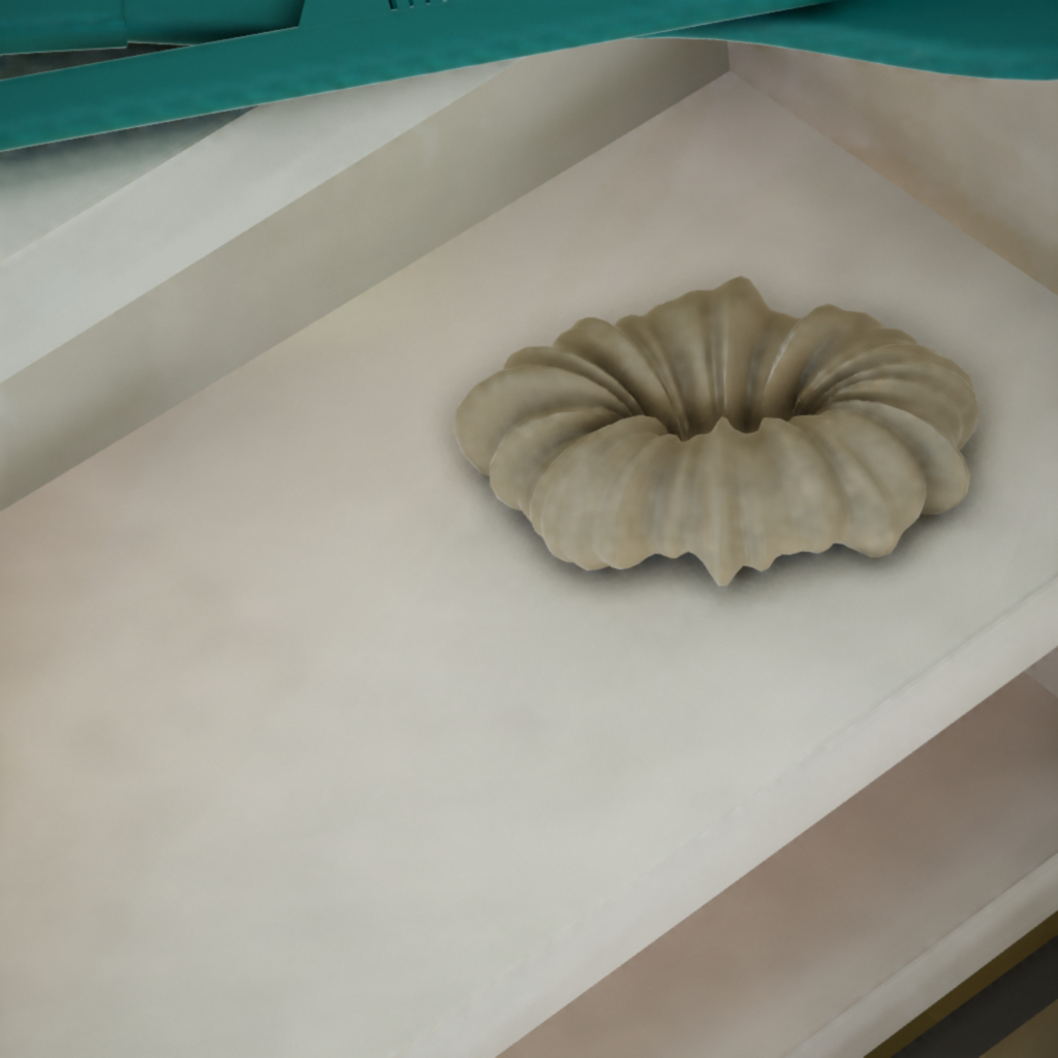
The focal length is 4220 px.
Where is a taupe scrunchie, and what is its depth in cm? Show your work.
Location: (748, 429)
Opposite edges: (489, 476), (973, 385)
Size in the image = √((973 − 489)² + (476 − 385)²) = 492 px
Physical size ≈ 7.1 cm
Distance from the camera = focal length × physical size / size in the image = 4220 × 7.1 / 492 = 60.9 cm
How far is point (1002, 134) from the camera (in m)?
0.631
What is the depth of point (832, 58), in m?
0.659
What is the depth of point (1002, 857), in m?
0.685
